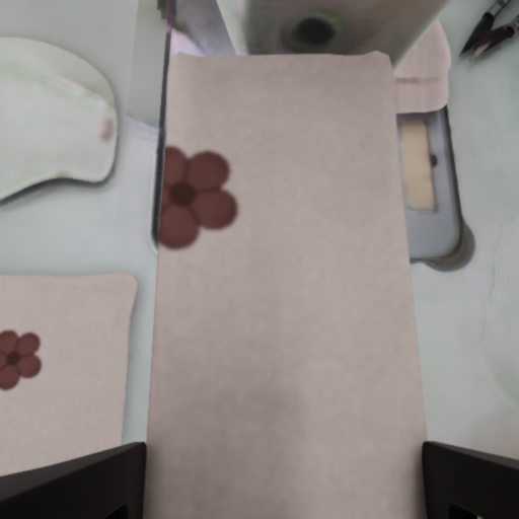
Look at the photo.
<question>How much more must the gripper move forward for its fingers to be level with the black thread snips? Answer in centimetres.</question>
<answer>20.1cm more.</answer>
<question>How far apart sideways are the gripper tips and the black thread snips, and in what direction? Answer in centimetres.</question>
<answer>Approximately 15.9cm to the right.</answer>
